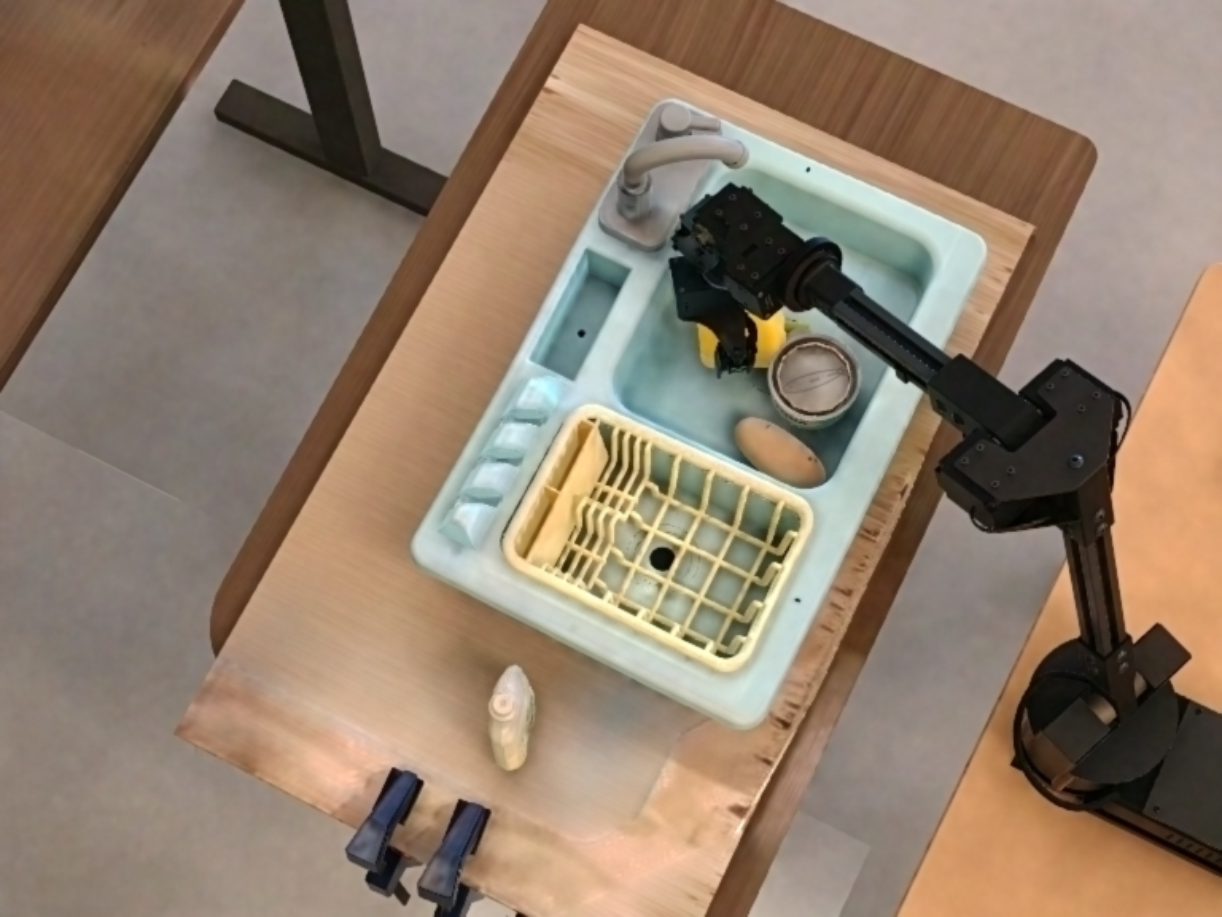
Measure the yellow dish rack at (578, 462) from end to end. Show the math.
Physical span: about 18.3 cm
Opposite edges: (535, 476), (779, 593)
Span in the image = sqrt((779 - 535)^2 + (593 - 476)^2) = 271 px
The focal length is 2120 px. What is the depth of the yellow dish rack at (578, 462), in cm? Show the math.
Depth = focal length * physical span / span in the image = 2120 * 18.3 / 271 = 143.2 cm
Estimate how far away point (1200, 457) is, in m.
1.549
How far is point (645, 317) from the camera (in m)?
1.491
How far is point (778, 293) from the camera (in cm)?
129.9
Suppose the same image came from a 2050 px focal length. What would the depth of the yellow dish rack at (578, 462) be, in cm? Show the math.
Depth = focal length * physical span / span in the image = 2050 * 18.3 / 271 = 138.4 cm
